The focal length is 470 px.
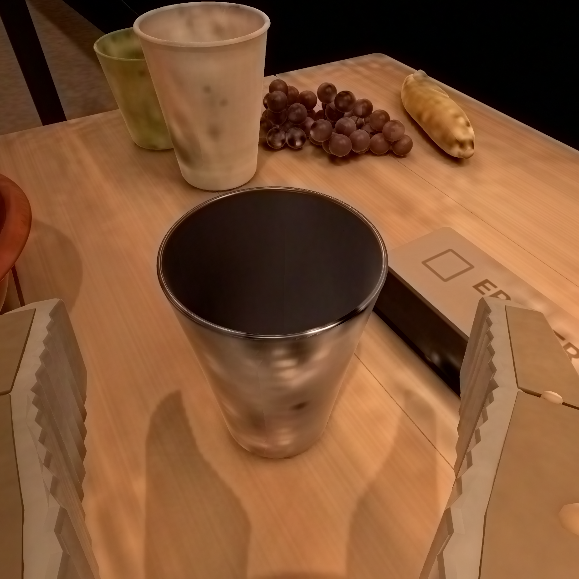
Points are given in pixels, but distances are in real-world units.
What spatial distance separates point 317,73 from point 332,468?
45.0 cm

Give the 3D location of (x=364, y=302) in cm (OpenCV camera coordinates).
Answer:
(2.2, 0.4, 13.7)

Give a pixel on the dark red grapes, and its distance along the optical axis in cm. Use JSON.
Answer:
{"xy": [335, 132], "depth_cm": 39.6}

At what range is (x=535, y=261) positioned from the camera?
305 mm

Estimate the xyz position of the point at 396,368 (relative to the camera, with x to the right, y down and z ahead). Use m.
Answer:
(0.056, 0.041, 0.246)

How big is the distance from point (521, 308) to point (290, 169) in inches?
11.57

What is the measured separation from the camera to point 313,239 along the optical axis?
18.8 cm

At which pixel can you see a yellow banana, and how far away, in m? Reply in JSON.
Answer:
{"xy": [446, 113], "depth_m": 0.388}

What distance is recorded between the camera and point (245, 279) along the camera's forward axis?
7.91 inches

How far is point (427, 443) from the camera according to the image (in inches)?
8.54

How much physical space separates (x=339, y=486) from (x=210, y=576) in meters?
0.06

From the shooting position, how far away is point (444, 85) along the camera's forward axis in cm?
50.2

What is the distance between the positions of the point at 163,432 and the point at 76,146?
0.29 meters

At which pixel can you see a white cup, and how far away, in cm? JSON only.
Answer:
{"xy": [199, 109], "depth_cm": 30.4}

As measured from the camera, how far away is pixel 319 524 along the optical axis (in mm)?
192

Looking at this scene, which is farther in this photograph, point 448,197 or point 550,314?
point 448,197

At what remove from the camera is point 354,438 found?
218mm

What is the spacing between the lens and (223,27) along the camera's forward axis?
1.107ft

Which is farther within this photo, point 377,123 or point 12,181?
point 377,123

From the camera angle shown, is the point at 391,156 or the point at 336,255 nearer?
the point at 336,255
